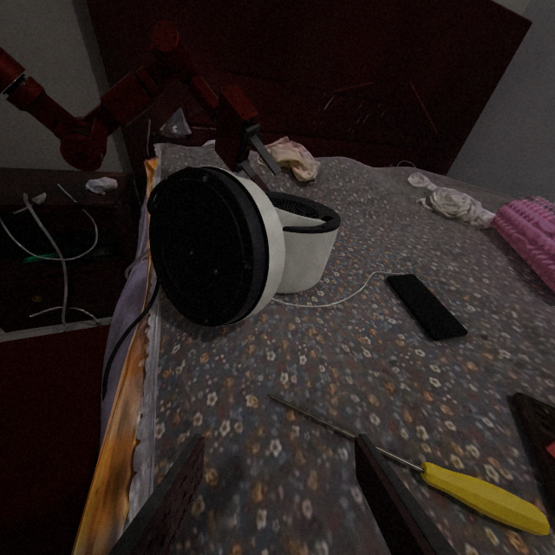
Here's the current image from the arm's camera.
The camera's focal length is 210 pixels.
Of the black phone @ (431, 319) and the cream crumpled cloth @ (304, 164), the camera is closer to the black phone.
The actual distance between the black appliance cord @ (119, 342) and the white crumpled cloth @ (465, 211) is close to 102.8 centimeters.
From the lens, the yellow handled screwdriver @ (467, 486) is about 18.5 centimeters away.
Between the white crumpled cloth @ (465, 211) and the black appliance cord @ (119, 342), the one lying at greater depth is the white crumpled cloth.
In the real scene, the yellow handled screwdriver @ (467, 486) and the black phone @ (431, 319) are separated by 23.0 centimeters, point to point.
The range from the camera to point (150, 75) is 45.2 centimeters.
